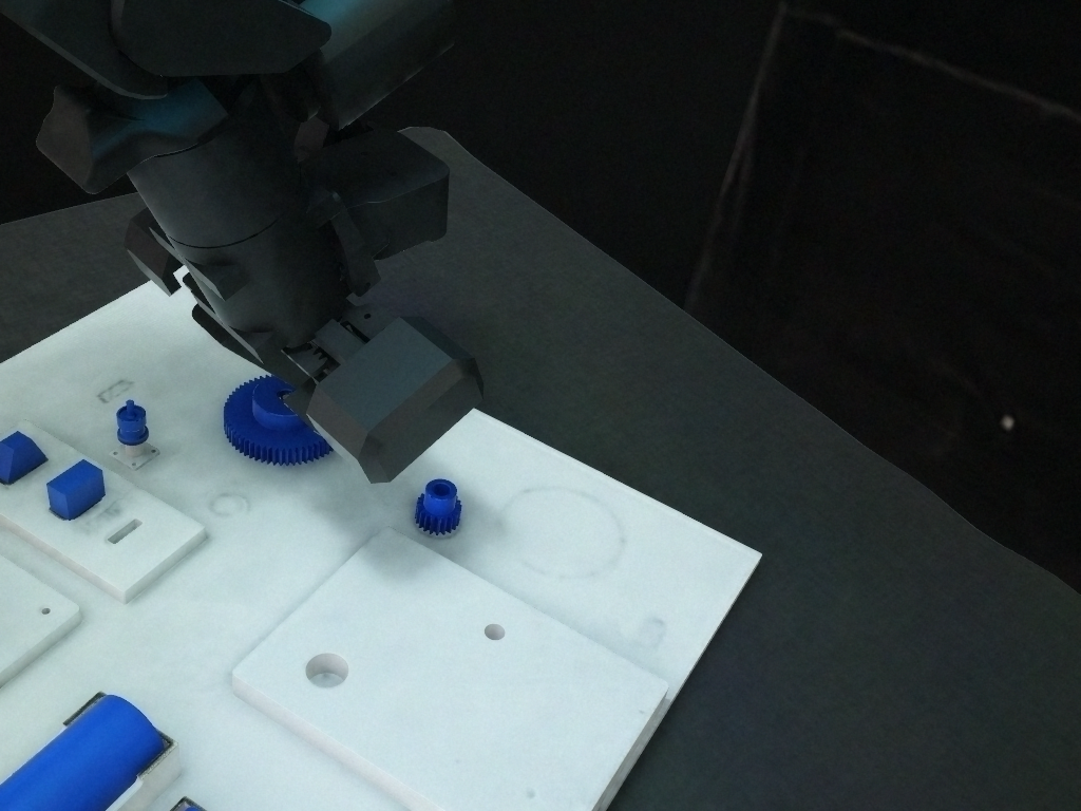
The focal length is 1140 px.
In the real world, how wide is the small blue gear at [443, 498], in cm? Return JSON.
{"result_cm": 2.1}

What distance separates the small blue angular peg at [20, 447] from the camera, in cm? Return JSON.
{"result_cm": 52.0}

